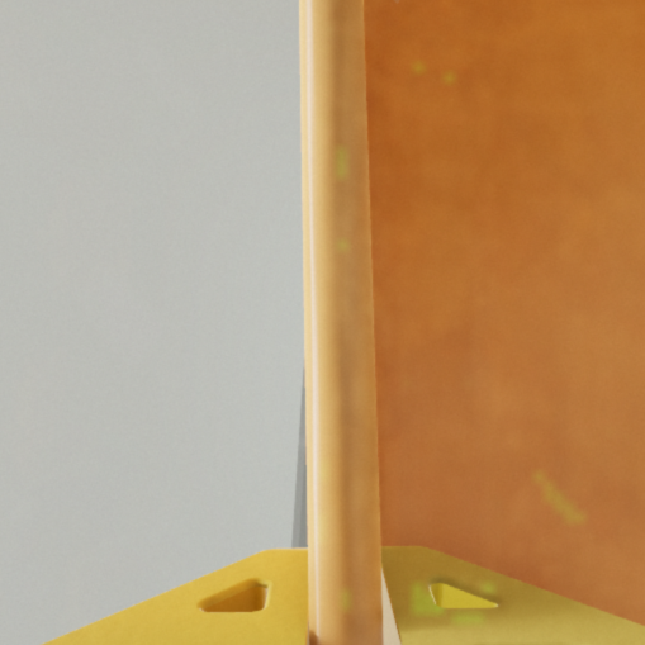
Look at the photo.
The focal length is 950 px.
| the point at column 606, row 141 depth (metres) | 0.160 |
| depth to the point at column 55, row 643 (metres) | 0.071 |
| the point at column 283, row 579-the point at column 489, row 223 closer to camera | point at column 283, row 579 |
